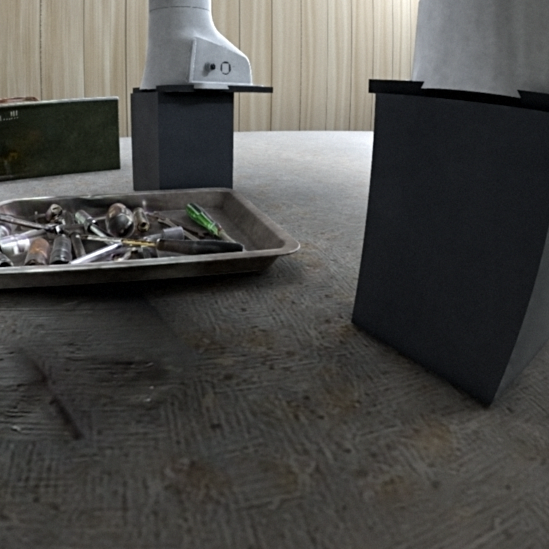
1. So how much further back is the surface at (196, 49) than the surface at (414, 172), then in metres?
0.319 m.
2. So how far is the dark green box seen at (48, 131) from the surface at (447, 78) in metres?
0.893 m.
3. Find the distance between the dark green box seen at (48, 131) and the camera. [metres]
0.823 m.
